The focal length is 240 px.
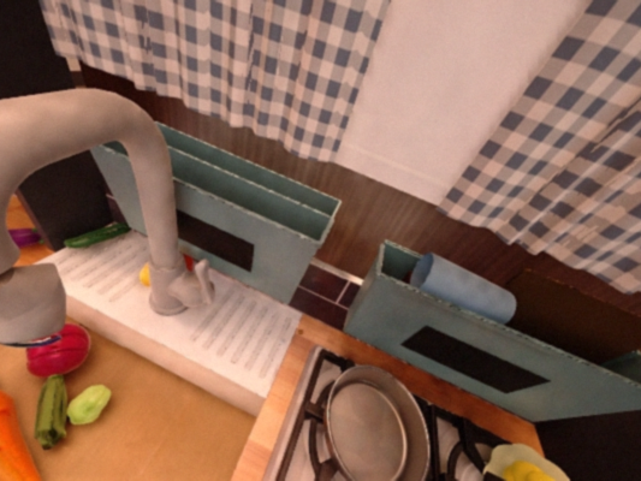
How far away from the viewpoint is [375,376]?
256 millimetres

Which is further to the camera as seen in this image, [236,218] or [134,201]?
[134,201]

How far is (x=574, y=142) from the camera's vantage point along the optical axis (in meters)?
0.154

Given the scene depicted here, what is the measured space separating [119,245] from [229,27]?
0.316 meters

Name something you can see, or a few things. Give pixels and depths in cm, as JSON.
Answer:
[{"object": "green cucumber", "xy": [111, 233], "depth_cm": 32.0}, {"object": "light green vegetable", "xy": [85, 414], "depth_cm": 23.8}, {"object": "orange carrot", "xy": [10, 450], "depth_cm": 20.6}, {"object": "tap lever", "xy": [189, 290], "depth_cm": 25.3}, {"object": "light blue cylinder", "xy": [451, 279], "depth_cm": 19.7}, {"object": "tap spout", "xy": [15, 144], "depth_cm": 9.0}]

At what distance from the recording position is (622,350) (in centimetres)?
22.2

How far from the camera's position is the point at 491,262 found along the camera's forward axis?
14.68 inches

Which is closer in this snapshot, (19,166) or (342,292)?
(19,166)

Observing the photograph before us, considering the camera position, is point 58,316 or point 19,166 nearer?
point 19,166

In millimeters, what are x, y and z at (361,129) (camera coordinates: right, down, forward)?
(30, -85, 186)

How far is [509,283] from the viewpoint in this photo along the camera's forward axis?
0.711ft

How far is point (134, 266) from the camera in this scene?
31.1 centimetres

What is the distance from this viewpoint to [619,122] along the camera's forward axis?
0.460 feet

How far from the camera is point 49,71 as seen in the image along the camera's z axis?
0.724ft

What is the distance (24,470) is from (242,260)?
264 millimetres

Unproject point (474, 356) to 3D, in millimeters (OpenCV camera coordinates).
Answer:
(142, 109, 233)

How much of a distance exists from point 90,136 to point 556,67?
246mm

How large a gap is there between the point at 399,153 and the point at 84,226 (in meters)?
0.406
